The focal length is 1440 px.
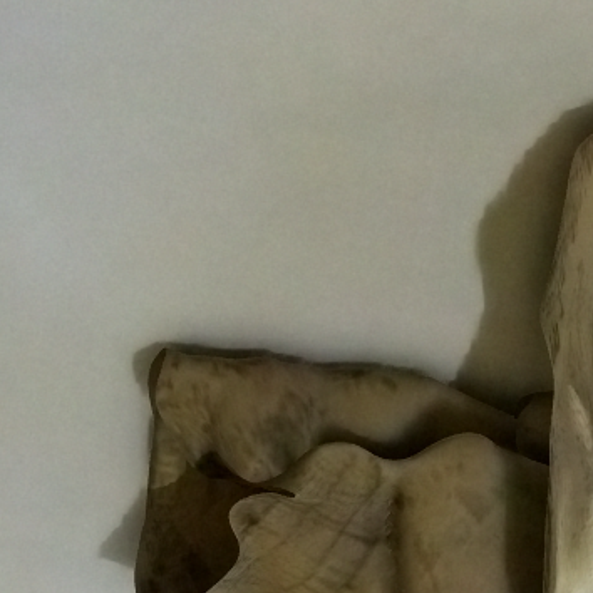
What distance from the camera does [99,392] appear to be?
1.325 feet

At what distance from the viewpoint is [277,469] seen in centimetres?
37.3

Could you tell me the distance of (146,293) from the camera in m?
0.375

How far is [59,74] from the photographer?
327mm

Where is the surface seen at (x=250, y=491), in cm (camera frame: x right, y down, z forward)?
(-1.4, 5.7, 42.3)

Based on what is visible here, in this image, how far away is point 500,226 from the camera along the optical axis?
0.355m

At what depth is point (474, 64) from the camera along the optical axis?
0.321 meters

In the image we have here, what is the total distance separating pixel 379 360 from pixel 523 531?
0.194 feet

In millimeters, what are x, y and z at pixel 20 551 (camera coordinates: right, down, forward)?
(-88, 82, 460)

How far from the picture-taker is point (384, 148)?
1.111 feet

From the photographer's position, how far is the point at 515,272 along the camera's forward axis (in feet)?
1.199

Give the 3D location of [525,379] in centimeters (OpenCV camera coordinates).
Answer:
(6.2, 2.3, 39.4)

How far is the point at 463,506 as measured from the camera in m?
0.369
